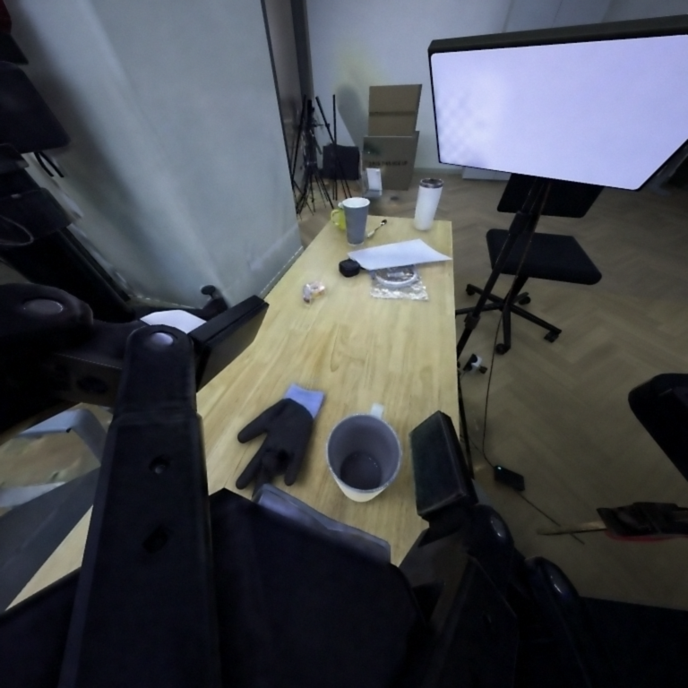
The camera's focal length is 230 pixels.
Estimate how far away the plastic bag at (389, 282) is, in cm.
67.2
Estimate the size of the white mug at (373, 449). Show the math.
Physical size ~ 8.4 cm
Endpoints: (330, 471), (398, 438)
Size in pixels = sqrt((398 - 330)**2 + (471 - 438)**2) = 76 px
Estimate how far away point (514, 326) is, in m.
1.499
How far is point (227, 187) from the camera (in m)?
1.260
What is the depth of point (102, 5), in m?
0.696
